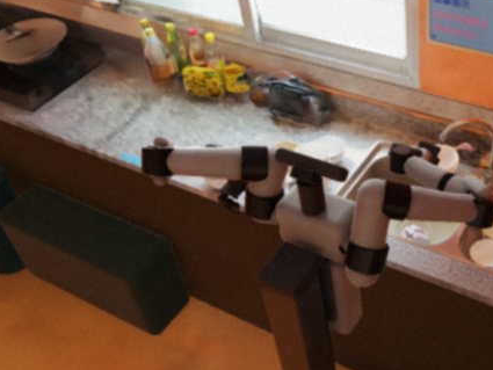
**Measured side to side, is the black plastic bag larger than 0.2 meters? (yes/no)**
No.

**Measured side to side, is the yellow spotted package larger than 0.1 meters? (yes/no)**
Yes.

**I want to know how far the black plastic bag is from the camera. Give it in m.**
2.60 meters.

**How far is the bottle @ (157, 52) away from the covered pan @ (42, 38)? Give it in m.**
0.65 meters.

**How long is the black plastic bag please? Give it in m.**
0.42 meters.

